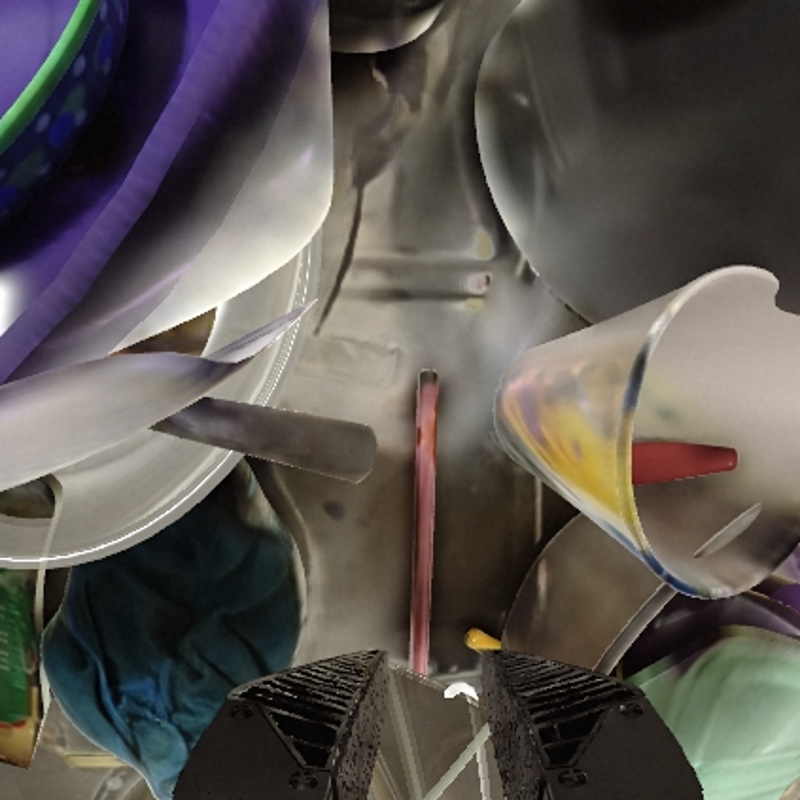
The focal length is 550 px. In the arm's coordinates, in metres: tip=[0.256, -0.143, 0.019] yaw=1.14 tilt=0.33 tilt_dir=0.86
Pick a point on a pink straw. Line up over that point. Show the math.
Pink straw: pixel (426, 400)
Going straight down, the gripper lands at: (370, 563)
Offset right in the picture ≈ 0.021 m
Offset up in the picture ≈ 0.068 m
Picture right, in the arm's axes = (cos(yaw), sin(yaw)) = (cos(1.14), sin(1.14)) = (0.418, 0.909)
Picture up, in the arm's axes = (-sin(yaw), cos(yaw)) = (-0.909, 0.418)
Move = offset right * picture right + offset up * picture up = 0.021 * (0.418, 0.909) + 0.068 * (-0.909, 0.418) = (-0.053, 0.048) m
New position = tip + move = (0.256, -0.143) + (-0.053, 0.048) = (0.203, -0.095) m
Distance to move = sqrt((-0.053)^2 + 0.048^2) = 0.072 m
Lined up before the move (within 0.02 m)? 0.072 >= 0.02, so no
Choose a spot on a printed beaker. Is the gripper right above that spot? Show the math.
Printed beaker: pixel (700, 390)
Going straight down, the gripper lands at: (370, 563)
Offset right in the picture ≈ 0.107 m
Offset up in the picture ≈ 0.072 m
Picture right, in the arm's axes = (cos(yaw), sin(yaw)) = (cos(1.14), sin(1.14)) = (0.418, 0.909)
Picture up, in the arm's axes = (-sin(yaw), cos(yaw)) = (-0.909, 0.418)
Move = offset right * picture right + offset up * picture up = 0.107 * (0.418, 0.909) + 0.072 * (-0.909, 0.418) = (-0.021, 0.127) m
New position = tip + move = (0.256, -0.143) + (-0.021, 0.127) = (0.235, -0.016) m
Distance to move = sqrt((-0.021)^2 + 0.127^2) = 0.129 m
Lined up (within 0.02 m)? 0.129 >= 0.02, so no
